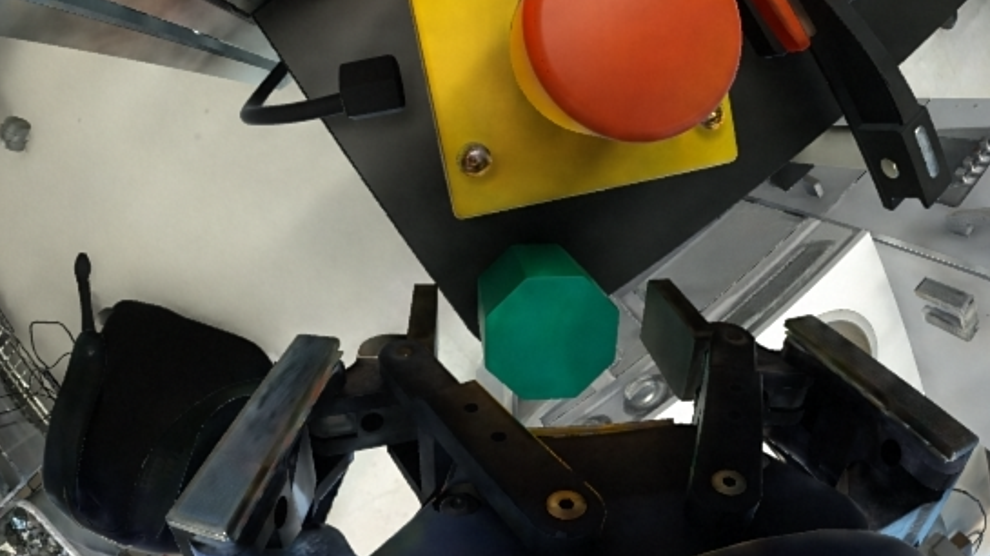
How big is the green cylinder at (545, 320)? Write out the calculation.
Physical size ≈ 3.8 cm
Opposite edges: (492, 374), (590, 276)
Size in pixels = √((590 − 492)² + (374 − 276)²) = 139 px
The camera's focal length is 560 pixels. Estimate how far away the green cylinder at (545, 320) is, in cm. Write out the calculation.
Depth = focal length × physical size ÷ size in pixels = 560 × 3.8 ÷ 139 = 15.3 cm
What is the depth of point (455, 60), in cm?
12.2
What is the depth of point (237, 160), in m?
0.898
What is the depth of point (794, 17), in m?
0.152
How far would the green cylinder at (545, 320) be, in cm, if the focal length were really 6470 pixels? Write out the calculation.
Depth = focal length × physical size ÷ size in pixels = 6470 × 3.8 ÷ 139 = 176.9 cm
